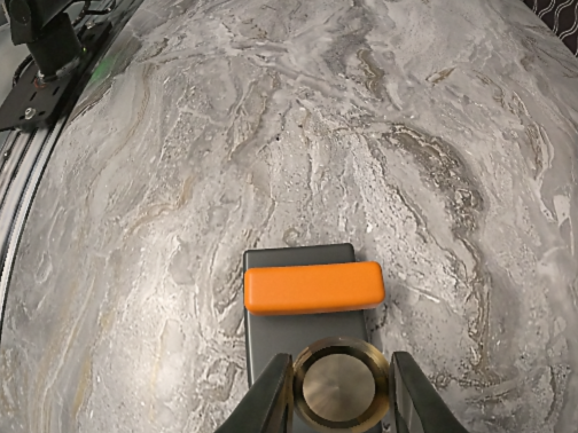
- Between the orange block at (330, 289) and pixel (237, 62), how far is it?
- My estimate is 10.4 inches.
- Is the orange block at (330, 289) or pixel (57, 54) the nearer one?
- It's the orange block at (330, 289).
- Let me know the depth of pixel (92, 149).
- Pixel (92, 149) sits about 11.0 inches away.
- Can you tell how far pixel (234, 239) is from the camera?
- The depth is 9.0 inches.
- So is pixel (387, 199) further from the camera than 7 inches, would you say?
- yes
